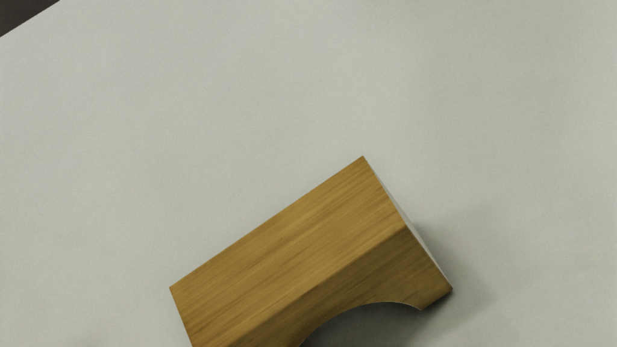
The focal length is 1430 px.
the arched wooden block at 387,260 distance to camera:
333 mm
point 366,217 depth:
336 mm
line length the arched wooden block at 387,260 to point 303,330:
26 mm
